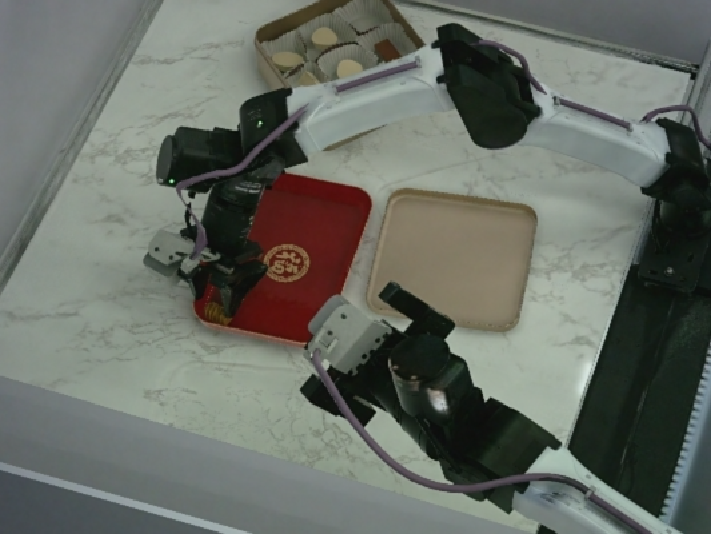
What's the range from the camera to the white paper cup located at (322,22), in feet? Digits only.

8.7

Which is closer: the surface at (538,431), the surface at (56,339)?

surface at (538,431)

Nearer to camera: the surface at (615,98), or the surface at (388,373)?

surface at (388,373)

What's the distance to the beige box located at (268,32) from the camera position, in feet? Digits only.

8.6

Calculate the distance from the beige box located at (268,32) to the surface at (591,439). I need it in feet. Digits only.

2.3

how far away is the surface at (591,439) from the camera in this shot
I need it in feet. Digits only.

7.5

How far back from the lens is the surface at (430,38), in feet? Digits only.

8.7

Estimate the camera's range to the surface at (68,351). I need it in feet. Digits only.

7.8

